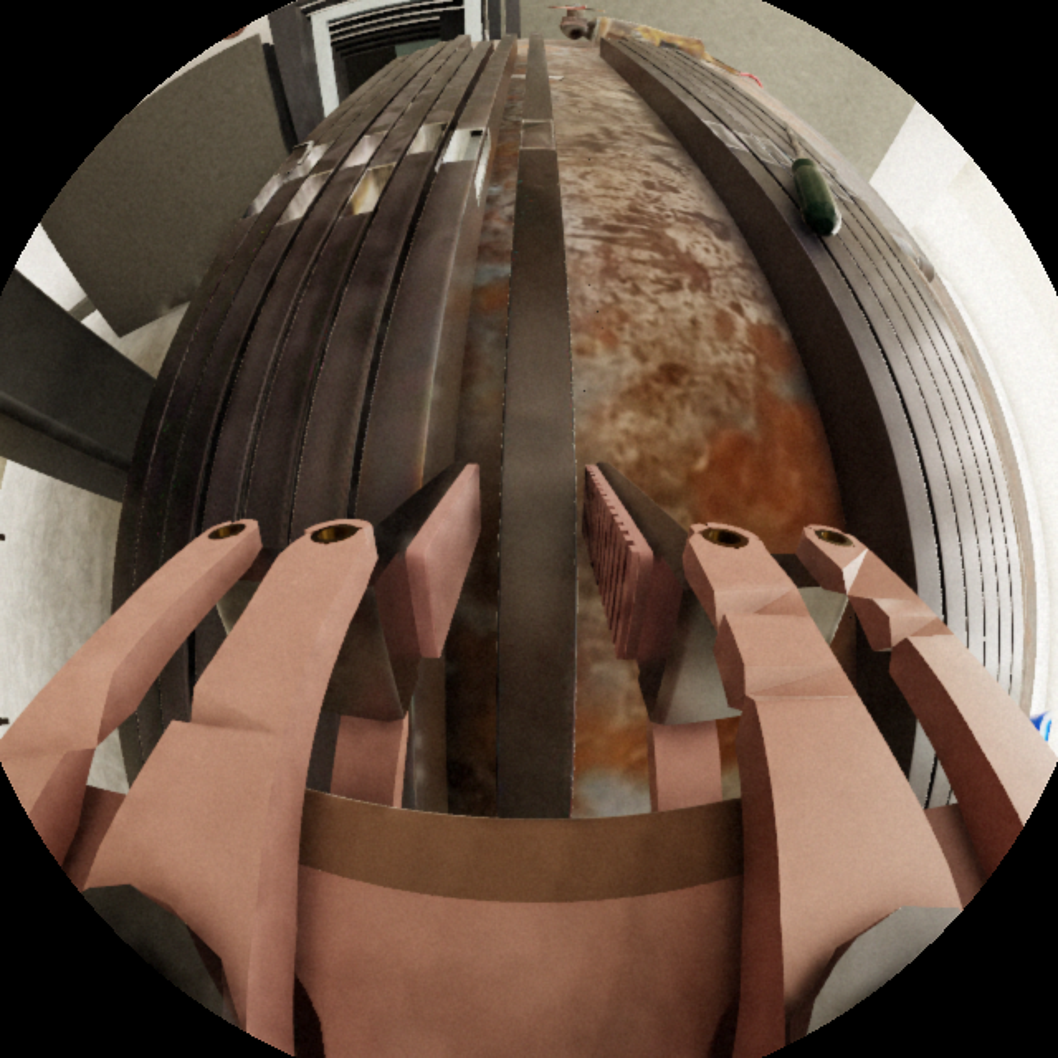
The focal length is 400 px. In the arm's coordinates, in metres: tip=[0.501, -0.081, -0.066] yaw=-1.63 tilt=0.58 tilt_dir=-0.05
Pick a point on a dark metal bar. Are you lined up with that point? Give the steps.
Dark metal bar: at (285, 195)
Going straight down, the gripper lands at: (531, 513)
Error right in the picture: about -0.140 m
Error up in the picture: about 0.178 m
Picture right, in the arm's axes = (cos(yaw), sin(yaw)) = (cos(-1.63), sin(-1.63)) = (-0.059, -0.998)
Picture up, in the arm's axes = (-sin(yaw), cos(yaw)) = (0.998, -0.059)
Move = error right * picture right + error up * picture up = -0.140 * (-0.059, -0.998) + 0.178 * (0.998, -0.059) = (0.186, 0.129) m
Target = tip + move = (0.501, -0.081) + (0.186, 0.129) = (0.687, 0.048) m
Length of the move = sqrt(0.186^2 + 0.129^2) = 0.226 m
Lined up (within 0.02 m)? 0.226 >= 0.02, so no
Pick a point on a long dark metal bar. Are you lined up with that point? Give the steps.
Long dark metal bar: at (270, 323)
Going straight down, the gripper lands at: (531, 513)
Error right in the picture: about -0.098 m
Error up in the picture: about 0.066 m
Picture right, in the arm's axes = (cos(yaw), sin(yaw)) = (cos(-1.63), sin(-1.63)) = (-0.059, -0.998)
Picture up, in the arm's axes = (-sin(yaw), cos(yaw)) = (0.998, -0.059)
Move = error right * picture right + error up * picture up = -0.098 * (-0.059, -0.998) + 0.066 * (0.998, -0.059) = (0.072, 0.094) m
Target = tip + move = (0.501, -0.081) + (0.072, 0.094) = (0.573, 0.013) m
Length of the move = sqrt(0.072^2 + 0.094^2) = 0.118 m
Lined up (within 0.02 m)? 0.118 >= 0.02, so no
